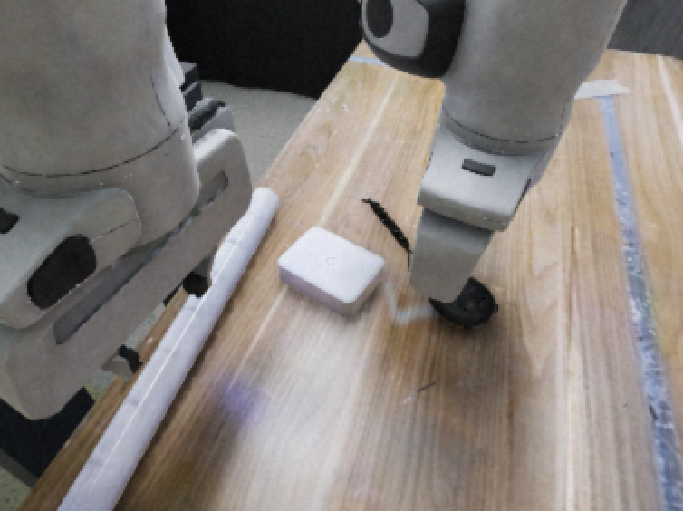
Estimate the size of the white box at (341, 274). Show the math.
Physical size ≈ 10.1 cm
Edges: (291, 246), (371, 292)
Size in pixels = √((371 - 291)² + (292 - 246)²) = 92 px
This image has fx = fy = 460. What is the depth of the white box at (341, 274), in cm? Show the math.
Depth = focal length × physical size / size in pixels = 460 × 10.1 / 92 = 50.5 cm
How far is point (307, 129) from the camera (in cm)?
73.9
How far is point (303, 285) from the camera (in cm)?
49.1
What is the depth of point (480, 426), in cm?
39.7
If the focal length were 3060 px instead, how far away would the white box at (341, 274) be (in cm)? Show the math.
Depth = focal length × physical size / size in pixels = 3060 × 10.1 / 92 = 335.9 cm
